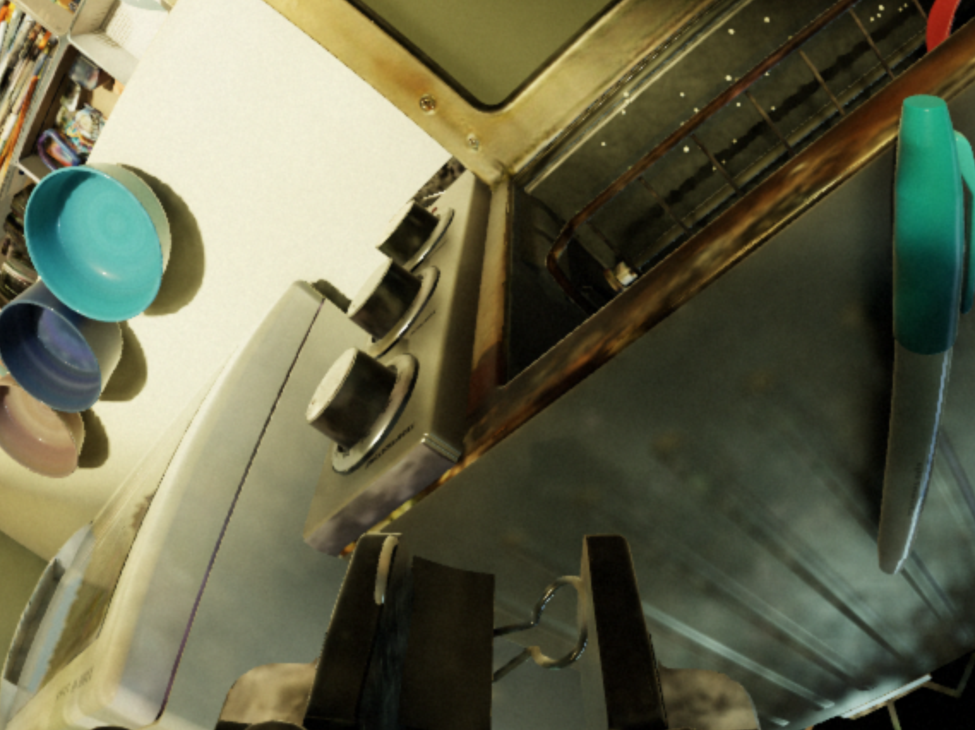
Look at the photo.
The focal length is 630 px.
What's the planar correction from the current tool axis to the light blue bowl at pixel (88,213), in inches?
left 11.8 inches, up 1.0 inches

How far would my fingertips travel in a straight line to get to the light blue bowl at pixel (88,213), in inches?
16.9 inches

